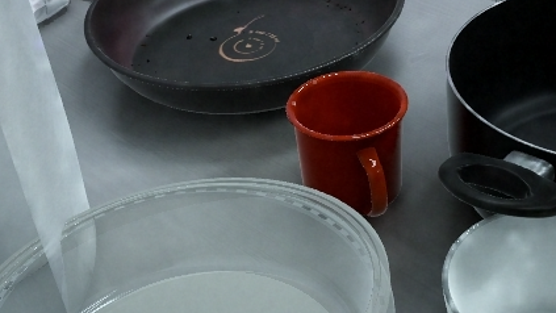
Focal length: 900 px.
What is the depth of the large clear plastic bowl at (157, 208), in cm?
61.7
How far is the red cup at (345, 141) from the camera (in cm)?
68.8
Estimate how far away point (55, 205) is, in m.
0.61
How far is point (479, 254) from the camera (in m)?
0.57
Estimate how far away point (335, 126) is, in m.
0.74
